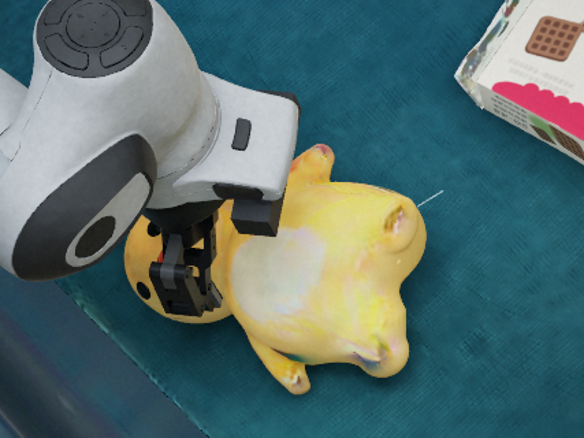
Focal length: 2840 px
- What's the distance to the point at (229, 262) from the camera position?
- 1.95 meters, roughly.
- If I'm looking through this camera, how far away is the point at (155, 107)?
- Close to 1.68 meters.
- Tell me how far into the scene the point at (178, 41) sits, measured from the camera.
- Roughly 1.68 meters.
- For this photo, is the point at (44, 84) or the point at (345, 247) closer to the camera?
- I'd say the point at (44, 84).
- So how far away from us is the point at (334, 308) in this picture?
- Roughly 1.92 meters from the viewpoint.
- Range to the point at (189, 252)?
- Somewhere near 1.89 meters.
